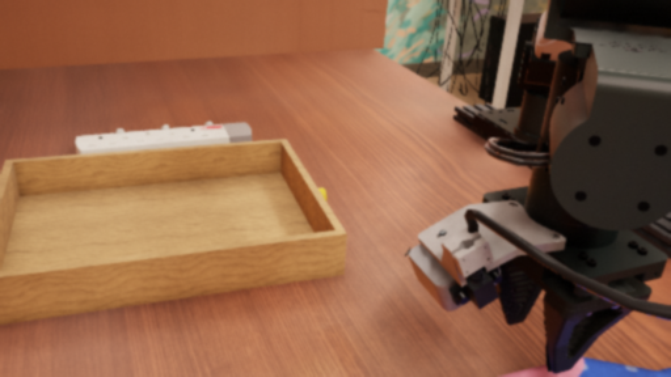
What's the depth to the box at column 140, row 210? 25 inches
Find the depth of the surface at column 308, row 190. 24 inches
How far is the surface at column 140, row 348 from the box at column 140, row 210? 8 inches
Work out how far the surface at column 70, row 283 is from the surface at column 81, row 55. 28 inches
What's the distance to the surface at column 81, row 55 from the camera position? 42 inches
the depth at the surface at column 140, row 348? 18 inches
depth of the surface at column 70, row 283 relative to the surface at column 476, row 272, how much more 5 inches
